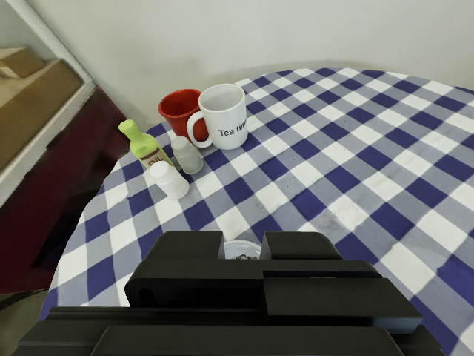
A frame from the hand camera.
What is the distance that the fingertips are from the grey shaker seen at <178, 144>? Answer: 7.8 inches
From the TCP, which is closer: the white container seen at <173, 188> or the green bottle? Answer: The white container
How far forward is the white mug seen at <216, 102>, measured from the fingertips along where the gripper points? Answer: 9.6 inches
sideways move needed to align with the white mug seen at <216, 102>? Answer: 1.7 inches left
